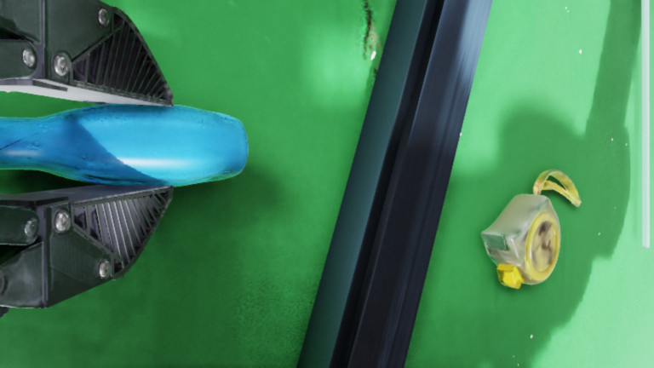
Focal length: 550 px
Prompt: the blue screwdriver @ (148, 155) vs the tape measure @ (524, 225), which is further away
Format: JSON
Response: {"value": "tape measure"}

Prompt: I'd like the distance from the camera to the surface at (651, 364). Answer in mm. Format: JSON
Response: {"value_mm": 670}

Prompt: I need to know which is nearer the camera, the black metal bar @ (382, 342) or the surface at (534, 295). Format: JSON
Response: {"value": "black metal bar @ (382, 342)"}

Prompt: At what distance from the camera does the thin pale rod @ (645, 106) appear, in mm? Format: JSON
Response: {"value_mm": 571}

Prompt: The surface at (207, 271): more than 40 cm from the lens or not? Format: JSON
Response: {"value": false}

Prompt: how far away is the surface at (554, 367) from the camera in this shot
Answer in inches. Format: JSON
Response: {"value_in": 19.3}

